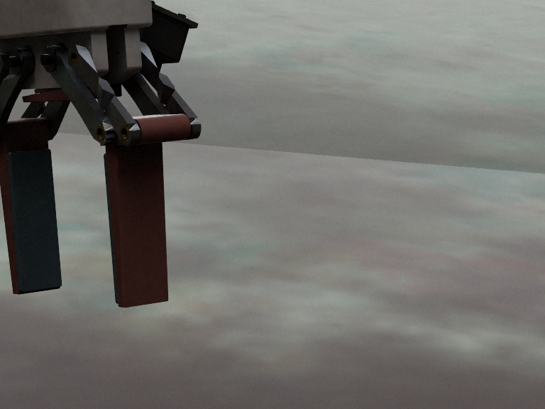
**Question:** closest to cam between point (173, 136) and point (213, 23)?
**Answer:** point (173, 136)

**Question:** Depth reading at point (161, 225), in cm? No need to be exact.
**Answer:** 81

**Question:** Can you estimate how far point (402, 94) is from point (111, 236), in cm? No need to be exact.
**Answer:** 124

